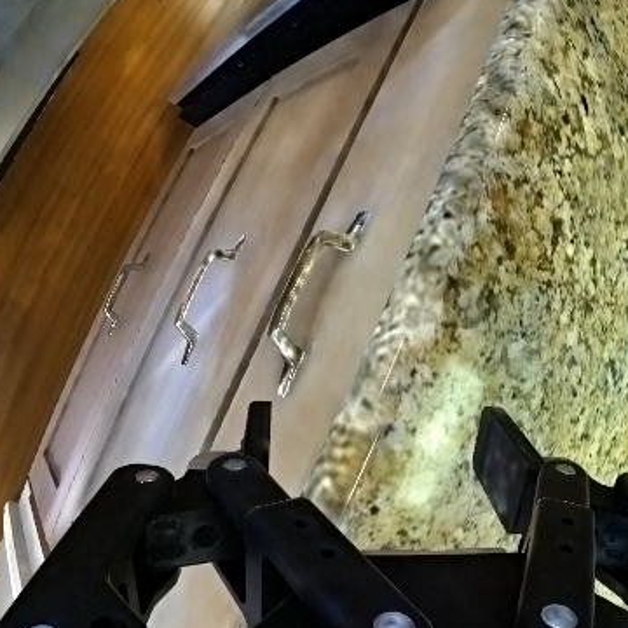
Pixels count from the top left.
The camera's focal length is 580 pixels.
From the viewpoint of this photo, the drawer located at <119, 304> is 85.7 centimeters away.
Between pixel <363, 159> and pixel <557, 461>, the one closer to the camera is pixel <557, 461>.
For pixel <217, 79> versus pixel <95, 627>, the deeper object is pixel <217, 79>.
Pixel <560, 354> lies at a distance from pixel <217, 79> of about 77.8 centimeters.
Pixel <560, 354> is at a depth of 32.3 centimeters.
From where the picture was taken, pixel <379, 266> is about 33.4 centimeters away.
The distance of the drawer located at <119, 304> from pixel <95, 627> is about 83.4 centimeters.
